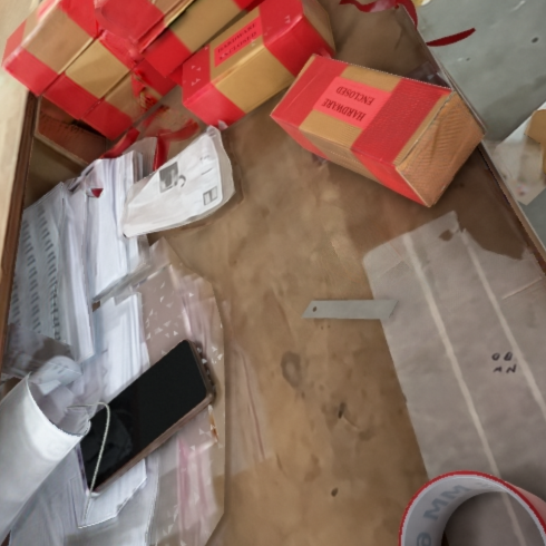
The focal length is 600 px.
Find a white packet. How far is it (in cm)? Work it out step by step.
Location: (174, 185)
Edge pixels: (126, 235), (228, 156)
Span in the image = sqrt((228 - 126)^2 + (235 - 156)^2) = 129 px
Actual span ≈ 16.0 cm
Distance from the camera = focal length * actual span / span in the image = 600 * 16.0 / 129 = 74.4 cm
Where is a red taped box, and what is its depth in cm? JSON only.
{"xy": [401, 152], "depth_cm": 48.0}
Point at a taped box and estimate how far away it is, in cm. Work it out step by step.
Location: (114, 60)
Edge pixels: (77, 58), (109, 90)
Span in the image = sqrt((109 - 77)^2 + (90 - 58)^2) = 45 px
Actual span ≈ 6.8 cm
Distance from the camera = focal length * actual span / span in the image = 600 * 6.8 / 45 = 90.7 cm
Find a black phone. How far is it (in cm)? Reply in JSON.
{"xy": [148, 425], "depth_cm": 60.5}
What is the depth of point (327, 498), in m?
0.474
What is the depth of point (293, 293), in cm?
58.6
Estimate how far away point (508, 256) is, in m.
0.456
